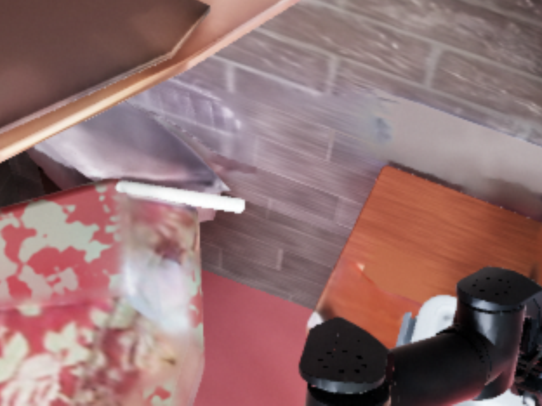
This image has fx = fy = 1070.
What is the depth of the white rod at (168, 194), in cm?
185.2
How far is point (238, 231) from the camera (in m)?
2.214
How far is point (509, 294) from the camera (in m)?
1.153
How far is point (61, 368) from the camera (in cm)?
169.6
